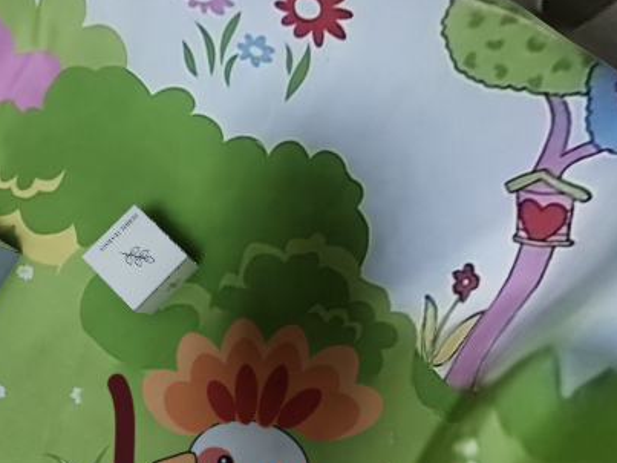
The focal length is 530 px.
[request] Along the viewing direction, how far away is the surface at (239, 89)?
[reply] 309 mm
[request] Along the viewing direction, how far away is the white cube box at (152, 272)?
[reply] 266 mm
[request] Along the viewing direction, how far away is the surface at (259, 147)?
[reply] 311 mm
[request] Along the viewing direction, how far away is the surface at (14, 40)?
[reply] 325 mm
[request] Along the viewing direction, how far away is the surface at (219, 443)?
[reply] 291 mm
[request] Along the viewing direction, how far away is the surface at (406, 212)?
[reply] 301 mm
